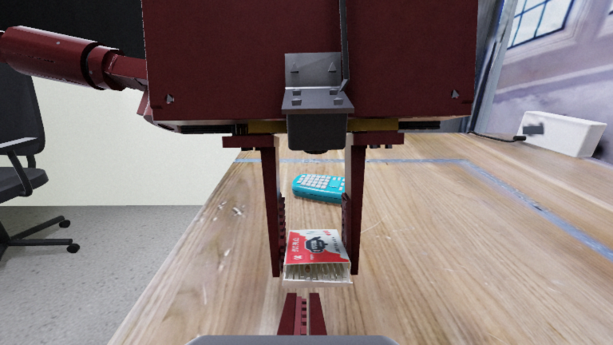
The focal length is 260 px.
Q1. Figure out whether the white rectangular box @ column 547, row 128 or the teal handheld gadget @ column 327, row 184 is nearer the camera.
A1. the teal handheld gadget

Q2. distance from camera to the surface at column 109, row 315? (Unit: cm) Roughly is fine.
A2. 116 centimetres

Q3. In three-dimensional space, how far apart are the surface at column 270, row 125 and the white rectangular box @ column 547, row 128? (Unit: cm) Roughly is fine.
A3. 72 centimetres

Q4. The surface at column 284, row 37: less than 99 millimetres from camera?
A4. no

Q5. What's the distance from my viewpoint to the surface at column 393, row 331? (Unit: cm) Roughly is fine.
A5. 20 centimetres

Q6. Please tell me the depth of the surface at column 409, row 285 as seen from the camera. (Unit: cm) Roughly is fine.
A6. 24 centimetres

